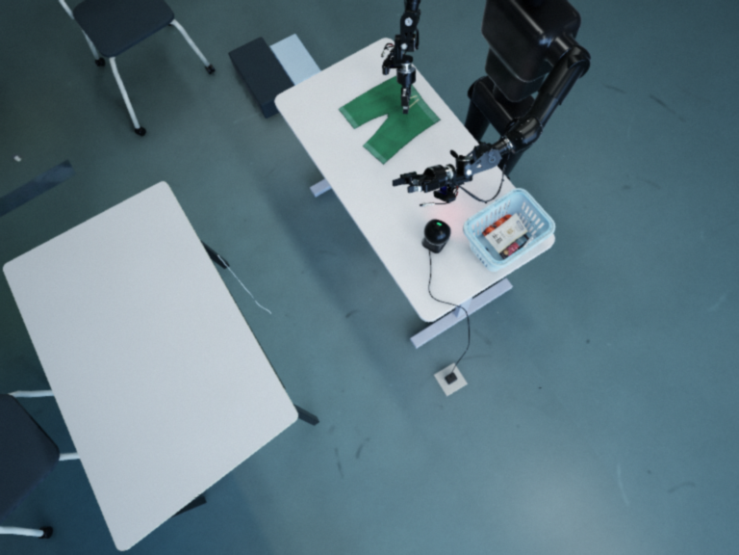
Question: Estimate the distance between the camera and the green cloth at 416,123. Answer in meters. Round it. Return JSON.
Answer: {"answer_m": 2.3}

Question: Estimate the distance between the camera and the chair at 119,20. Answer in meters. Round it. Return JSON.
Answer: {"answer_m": 3.0}

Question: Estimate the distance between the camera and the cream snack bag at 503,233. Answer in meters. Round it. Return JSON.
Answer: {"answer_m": 2.0}

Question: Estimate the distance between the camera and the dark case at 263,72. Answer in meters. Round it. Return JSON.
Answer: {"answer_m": 3.2}

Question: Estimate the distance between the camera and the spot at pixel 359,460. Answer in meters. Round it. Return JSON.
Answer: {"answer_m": 2.5}

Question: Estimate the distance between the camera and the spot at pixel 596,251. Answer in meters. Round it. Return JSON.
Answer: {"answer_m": 2.8}

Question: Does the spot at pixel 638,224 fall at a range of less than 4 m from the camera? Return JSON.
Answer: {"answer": true}

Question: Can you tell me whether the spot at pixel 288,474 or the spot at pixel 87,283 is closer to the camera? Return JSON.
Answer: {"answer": "spot at pixel 87,283"}

